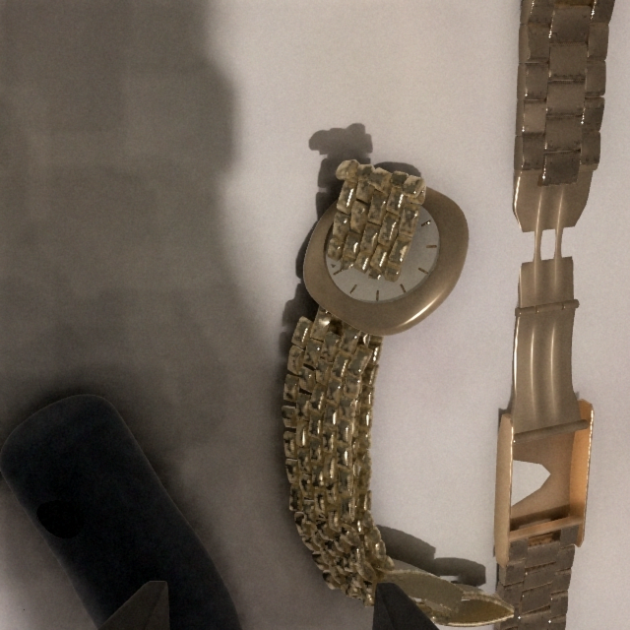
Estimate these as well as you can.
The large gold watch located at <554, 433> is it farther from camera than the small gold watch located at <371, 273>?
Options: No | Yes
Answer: Yes
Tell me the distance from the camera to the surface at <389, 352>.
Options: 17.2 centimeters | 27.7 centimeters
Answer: 17.2 centimeters
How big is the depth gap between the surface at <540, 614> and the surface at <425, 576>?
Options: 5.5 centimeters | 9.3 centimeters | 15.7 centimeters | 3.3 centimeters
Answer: 3.3 centimeters
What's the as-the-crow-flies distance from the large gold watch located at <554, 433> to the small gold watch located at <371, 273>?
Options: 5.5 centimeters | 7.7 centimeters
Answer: 7.7 centimeters
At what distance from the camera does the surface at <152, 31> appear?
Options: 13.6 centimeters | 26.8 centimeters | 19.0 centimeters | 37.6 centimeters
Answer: 13.6 centimeters
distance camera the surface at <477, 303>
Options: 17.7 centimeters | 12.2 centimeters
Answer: 17.7 centimeters
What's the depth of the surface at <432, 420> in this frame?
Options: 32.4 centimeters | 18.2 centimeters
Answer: 18.2 centimeters
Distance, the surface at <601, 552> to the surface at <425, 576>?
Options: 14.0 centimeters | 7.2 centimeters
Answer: 7.2 centimeters
